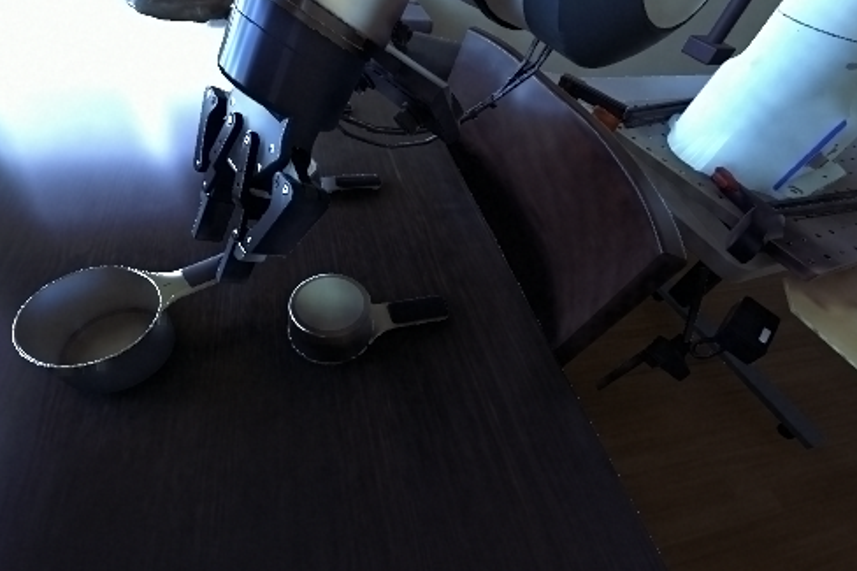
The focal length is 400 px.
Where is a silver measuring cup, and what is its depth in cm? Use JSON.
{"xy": [338, 315], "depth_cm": 30.7}
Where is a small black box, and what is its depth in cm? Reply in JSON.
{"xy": [756, 327], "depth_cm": 37.5}
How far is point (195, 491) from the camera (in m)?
0.252
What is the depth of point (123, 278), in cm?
30.3
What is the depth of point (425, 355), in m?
0.336
